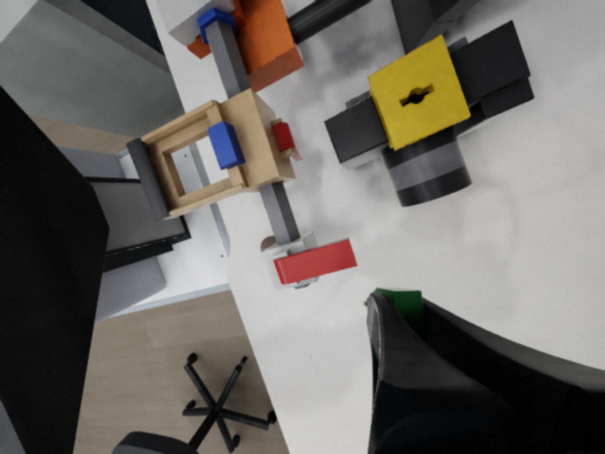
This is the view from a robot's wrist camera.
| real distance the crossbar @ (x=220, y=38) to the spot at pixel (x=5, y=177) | 0.34 m |
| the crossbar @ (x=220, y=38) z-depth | 0.13 m |
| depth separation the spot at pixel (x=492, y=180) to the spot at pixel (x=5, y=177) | 0.07 m |
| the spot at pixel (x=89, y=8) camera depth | 0.55 m |
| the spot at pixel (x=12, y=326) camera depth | 0.22 m |
